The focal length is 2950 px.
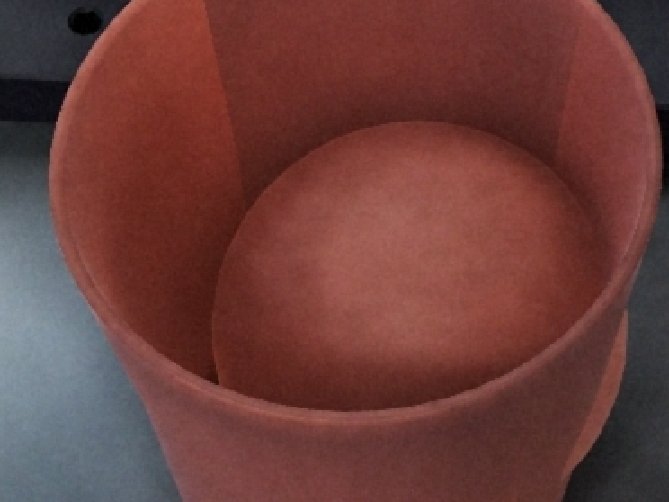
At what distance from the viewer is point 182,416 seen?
1.203 ft

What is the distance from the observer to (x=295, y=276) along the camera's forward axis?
1.278ft

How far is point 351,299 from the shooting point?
15.14 inches

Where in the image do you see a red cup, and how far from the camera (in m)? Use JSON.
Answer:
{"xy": [245, 94], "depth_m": 0.408}

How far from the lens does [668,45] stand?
18.13 inches

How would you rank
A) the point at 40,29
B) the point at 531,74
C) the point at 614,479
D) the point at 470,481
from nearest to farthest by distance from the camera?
the point at 470,481
the point at 531,74
the point at 614,479
the point at 40,29

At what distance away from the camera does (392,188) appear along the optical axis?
0.390m

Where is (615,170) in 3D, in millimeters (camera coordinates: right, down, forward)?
(37, -11, 386)

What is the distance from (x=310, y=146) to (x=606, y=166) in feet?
0.167

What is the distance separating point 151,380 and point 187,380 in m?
0.010

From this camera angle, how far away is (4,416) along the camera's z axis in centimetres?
44.4

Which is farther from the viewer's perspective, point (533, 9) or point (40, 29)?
point (40, 29)

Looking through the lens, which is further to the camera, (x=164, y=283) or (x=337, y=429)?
(x=164, y=283)

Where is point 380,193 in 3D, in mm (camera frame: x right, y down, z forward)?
(6, -8, 390)

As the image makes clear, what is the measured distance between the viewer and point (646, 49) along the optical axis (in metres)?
0.460

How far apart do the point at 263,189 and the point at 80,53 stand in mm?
54

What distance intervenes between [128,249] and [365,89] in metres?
0.043

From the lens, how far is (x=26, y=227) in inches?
18.17
